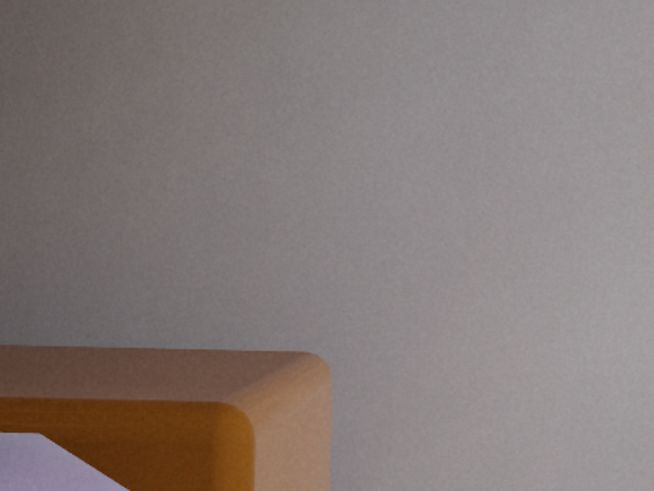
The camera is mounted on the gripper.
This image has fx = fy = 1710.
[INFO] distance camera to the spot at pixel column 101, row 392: 0.689m
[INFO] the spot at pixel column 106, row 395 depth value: 0.676m
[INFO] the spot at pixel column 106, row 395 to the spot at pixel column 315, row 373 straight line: 0.218m
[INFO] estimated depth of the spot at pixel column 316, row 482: 0.874m
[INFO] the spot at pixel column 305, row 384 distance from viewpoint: 0.831m
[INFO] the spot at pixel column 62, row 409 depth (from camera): 0.659m
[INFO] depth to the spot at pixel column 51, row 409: 0.659m
